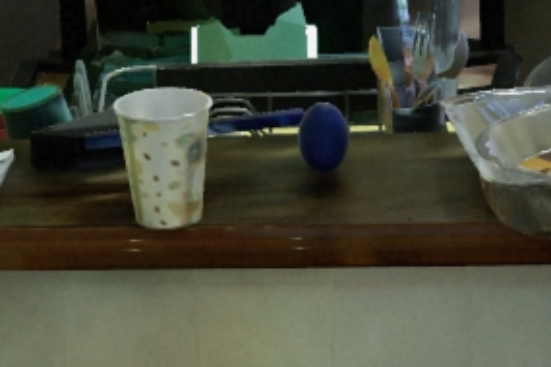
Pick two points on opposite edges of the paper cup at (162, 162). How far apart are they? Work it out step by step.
Real size ≈ 13.3 cm
Edges: (162, 88), (162, 229)
Size in pixels = 229 - 88 = 141 px
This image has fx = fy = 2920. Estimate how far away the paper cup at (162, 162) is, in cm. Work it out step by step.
Distance = focal length × real size / size in pixels = 2920 × 13.3 / 141 = 275.4 cm
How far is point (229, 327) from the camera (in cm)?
275.8
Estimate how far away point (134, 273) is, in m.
2.75
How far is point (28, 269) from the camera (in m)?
2.69
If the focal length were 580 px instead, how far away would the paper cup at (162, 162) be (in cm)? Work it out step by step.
Distance = focal length × real size / size in pixels = 580 × 13.3 / 141 = 54.7 cm
